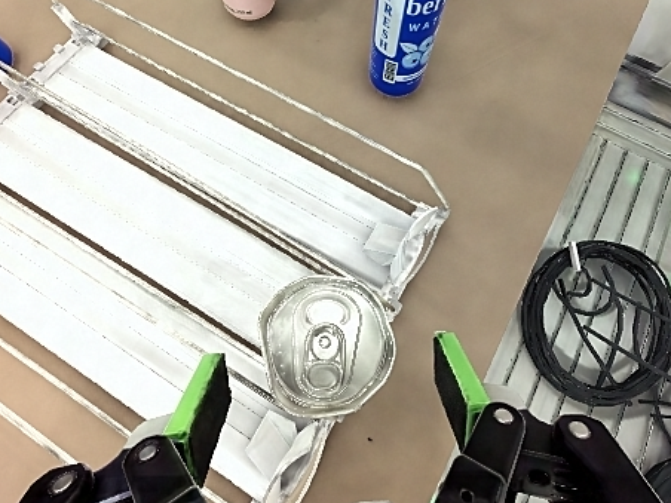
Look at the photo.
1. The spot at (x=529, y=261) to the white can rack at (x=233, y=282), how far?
23.4 centimeters.
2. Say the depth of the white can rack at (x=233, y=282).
27.6 centimeters.
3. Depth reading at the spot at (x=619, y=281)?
41.1 centimeters.
